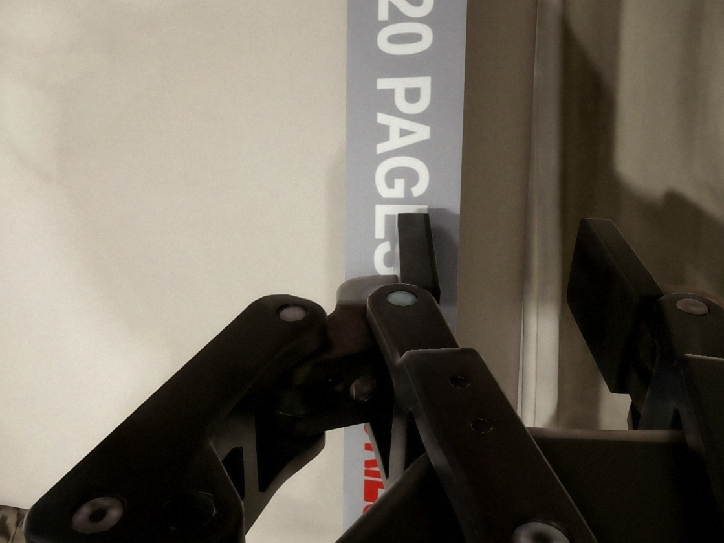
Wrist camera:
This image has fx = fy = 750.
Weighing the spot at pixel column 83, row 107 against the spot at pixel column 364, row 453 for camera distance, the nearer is the spot at pixel column 364, row 453.
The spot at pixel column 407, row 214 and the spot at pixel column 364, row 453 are 6.2 cm apart.
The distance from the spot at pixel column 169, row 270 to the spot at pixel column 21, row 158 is 7.4 cm.
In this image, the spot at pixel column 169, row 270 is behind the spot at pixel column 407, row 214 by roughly 13.0 cm.
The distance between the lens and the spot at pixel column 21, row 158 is 29.5 cm.
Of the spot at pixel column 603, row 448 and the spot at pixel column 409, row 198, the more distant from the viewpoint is the spot at pixel column 409, row 198.
